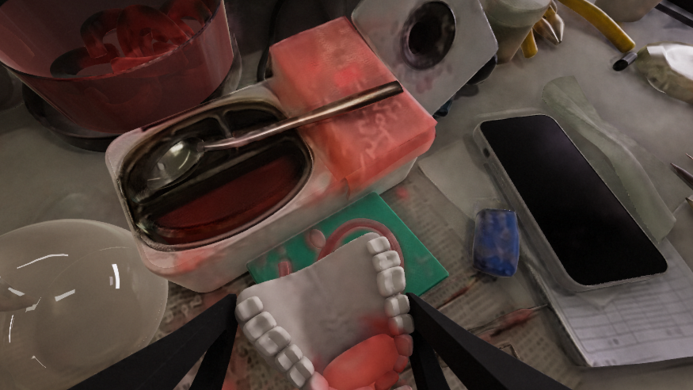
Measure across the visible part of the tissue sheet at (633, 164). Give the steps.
True span ≈ 15.2 cm
Endpoints: (562, 76), (672, 213)
Span in the image = sqrt((672 - 562)^2 + (213 - 76)^2) = 176 px
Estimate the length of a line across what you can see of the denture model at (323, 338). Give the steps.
True span ≈ 6.2 cm
Endpoints: (267, 364), (408, 299)
Span in the image = sqrt((408 - 267)^2 + (364 - 299)^2) = 155 px
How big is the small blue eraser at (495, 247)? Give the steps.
True span ≈ 4.8 cm
Endpoints: (493, 275), (500, 209)
Span in the image = sqrt((500 - 493)^2 + (275 - 209)^2) = 66 px
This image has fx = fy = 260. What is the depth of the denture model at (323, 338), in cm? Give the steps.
Depth = focal length * true span / span in the image = 260 * 6.2 / 155 = 10.4 cm
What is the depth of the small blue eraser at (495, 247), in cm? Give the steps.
Depth = focal length * true span / span in the image = 260 * 4.8 / 66 = 18.9 cm
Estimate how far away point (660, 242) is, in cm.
18.1
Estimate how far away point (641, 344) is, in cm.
15.6
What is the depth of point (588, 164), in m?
0.203
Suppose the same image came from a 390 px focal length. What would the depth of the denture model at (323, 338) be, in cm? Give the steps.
Depth = focal length * true span / span in the image = 390 * 6.2 / 155 = 15.6 cm
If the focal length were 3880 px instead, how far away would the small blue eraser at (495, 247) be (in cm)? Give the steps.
Depth = focal length * true span / span in the image = 3880 * 4.8 / 66 = 282.2 cm
